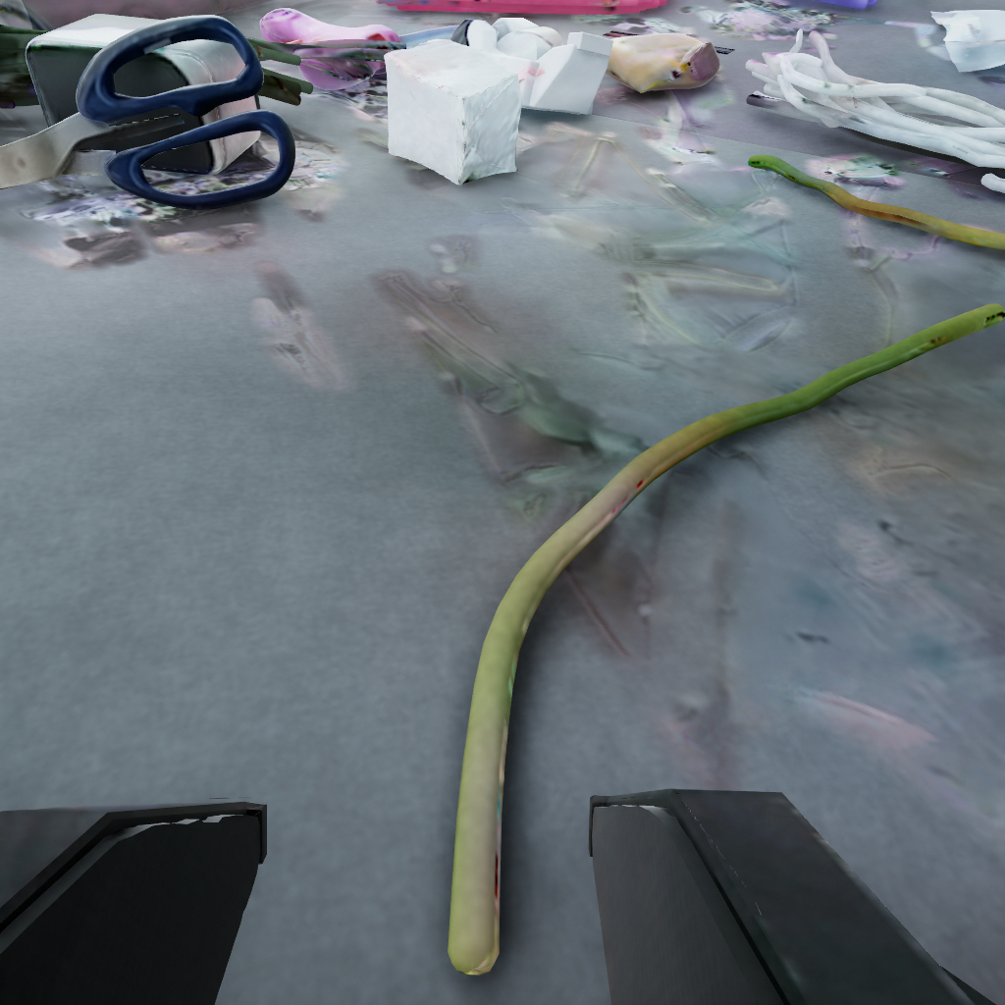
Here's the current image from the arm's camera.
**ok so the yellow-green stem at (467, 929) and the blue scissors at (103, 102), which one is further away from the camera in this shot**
The blue scissors

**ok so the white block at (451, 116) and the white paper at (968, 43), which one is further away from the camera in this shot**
The white paper

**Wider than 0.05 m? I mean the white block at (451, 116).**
Yep

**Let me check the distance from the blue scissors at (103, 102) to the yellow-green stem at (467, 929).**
350 mm

